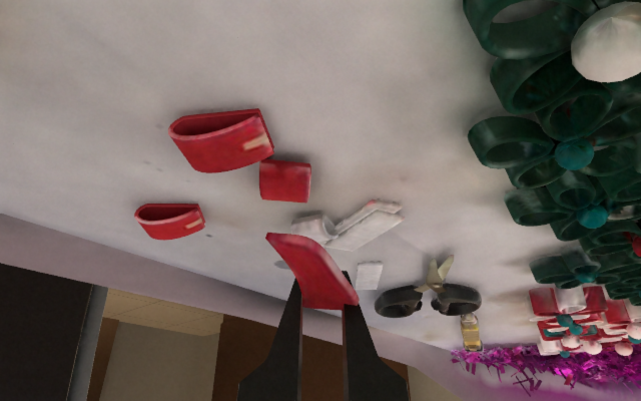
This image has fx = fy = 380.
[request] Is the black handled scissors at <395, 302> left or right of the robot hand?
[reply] right
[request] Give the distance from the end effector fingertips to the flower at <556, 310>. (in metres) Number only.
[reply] 0.216
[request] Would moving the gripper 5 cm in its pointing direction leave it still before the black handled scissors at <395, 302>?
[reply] Yes
